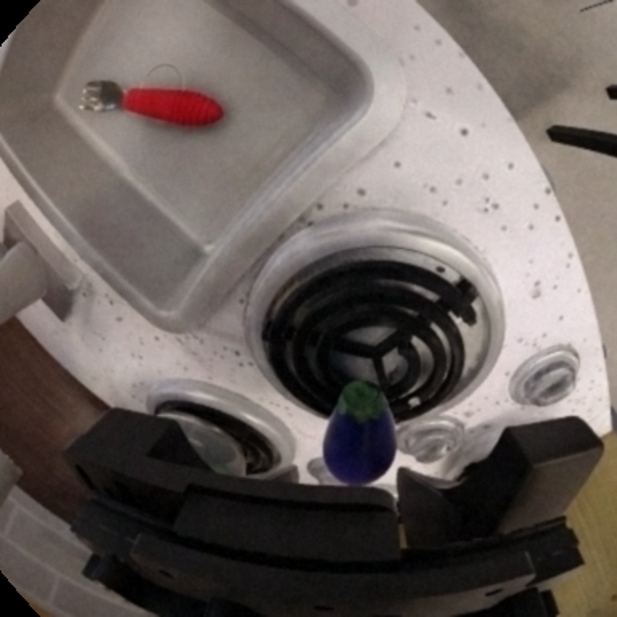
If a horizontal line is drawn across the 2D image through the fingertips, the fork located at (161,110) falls above it.
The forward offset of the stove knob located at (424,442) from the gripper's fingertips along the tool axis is 1.8 inches.
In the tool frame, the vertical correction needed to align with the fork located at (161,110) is 7.9 inches up.
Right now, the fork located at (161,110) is 9.4 inches from the gripper tips.
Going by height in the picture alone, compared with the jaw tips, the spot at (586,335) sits higher.
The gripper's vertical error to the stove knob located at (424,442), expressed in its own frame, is 0.9 inches down.
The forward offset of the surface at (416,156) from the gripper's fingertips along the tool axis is 0.4 inches.
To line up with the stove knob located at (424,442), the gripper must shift right.
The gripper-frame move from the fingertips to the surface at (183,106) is 3.9 inches to the left, 7.8 inches up and 2.2 inches forward.
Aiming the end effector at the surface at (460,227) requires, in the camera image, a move up.
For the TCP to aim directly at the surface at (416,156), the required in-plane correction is 1.0 inches to the right and 5.9 inches up.
